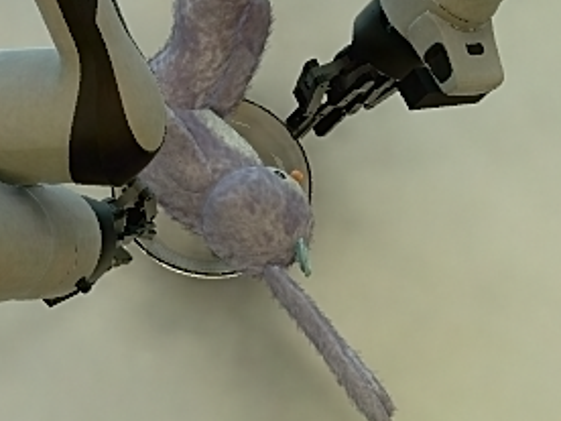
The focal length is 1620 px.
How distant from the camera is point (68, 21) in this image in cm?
107.9

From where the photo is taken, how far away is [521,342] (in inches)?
57.90

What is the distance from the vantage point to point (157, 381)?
4.678 ft

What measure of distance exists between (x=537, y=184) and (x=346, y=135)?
18.8 cm

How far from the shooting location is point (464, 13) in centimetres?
130.9

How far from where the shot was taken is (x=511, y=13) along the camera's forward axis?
1.607 m

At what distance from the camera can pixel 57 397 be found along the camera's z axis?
55.61 inches

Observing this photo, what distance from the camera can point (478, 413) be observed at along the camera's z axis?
4.726 ft

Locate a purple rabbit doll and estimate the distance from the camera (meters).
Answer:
(208, 157), 1.379 meters

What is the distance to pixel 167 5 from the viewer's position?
1574 mm

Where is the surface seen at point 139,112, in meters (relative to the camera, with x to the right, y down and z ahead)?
(-0.096, -0.066, 1.114)

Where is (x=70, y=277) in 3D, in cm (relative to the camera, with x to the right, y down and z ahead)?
(-15.6, 5.0, 121.9)
